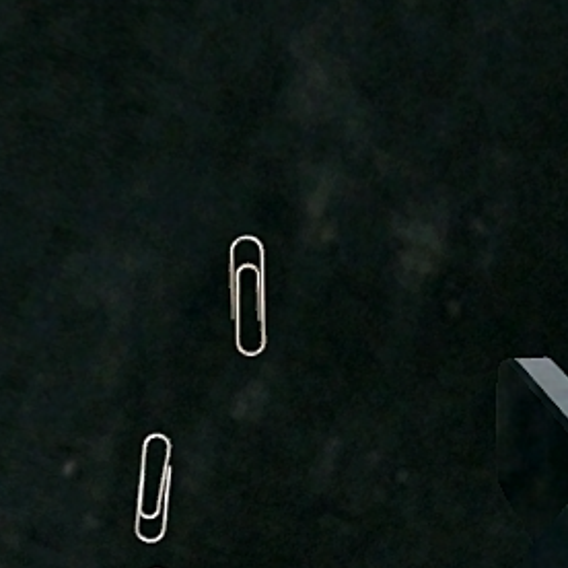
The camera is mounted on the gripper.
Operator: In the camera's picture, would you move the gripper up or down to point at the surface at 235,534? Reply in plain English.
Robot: Camera frame says down.
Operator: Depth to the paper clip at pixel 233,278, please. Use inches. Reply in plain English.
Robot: Somewhere near 8.4 in.
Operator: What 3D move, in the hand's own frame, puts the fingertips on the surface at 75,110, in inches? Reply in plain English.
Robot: Travel 1.3 in left, 1.7 in up and 2.6 in forward.
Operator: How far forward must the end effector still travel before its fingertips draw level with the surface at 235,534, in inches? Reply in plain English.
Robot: 2.6 in more.
